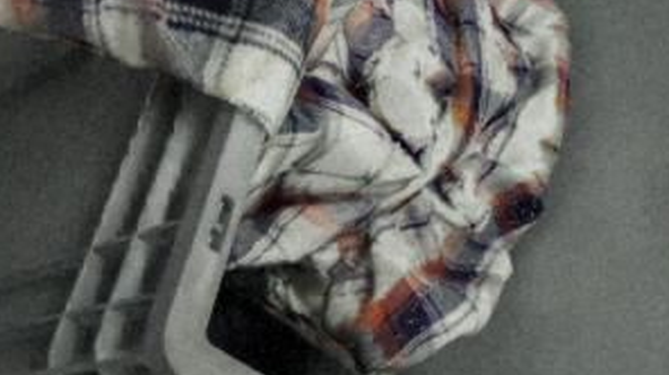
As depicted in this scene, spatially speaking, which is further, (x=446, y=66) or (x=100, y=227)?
(x=446, y=66)

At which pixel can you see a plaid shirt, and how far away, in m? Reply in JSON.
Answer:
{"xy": [385, 179], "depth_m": 0.574}

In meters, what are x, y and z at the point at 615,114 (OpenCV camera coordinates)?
(0.212, -0.057, 0.752)

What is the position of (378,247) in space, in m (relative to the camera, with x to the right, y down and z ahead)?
(0.026, 0.037, 0.600)

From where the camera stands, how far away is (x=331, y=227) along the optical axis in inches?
23.26

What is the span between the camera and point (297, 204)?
0.59 metres

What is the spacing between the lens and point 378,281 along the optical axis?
58.1cm

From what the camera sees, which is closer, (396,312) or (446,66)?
(396,312)

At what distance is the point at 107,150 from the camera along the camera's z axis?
442mm

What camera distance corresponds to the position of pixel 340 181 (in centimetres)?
56.5

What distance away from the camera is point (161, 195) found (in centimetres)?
36.2

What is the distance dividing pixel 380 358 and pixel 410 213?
12.4 centimetres

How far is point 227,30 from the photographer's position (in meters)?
0.35

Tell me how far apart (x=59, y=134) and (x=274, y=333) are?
1.110ft

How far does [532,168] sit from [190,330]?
1.501 feet

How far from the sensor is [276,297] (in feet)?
2.09

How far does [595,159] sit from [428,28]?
192 mm

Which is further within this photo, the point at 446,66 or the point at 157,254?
the point at 446,66
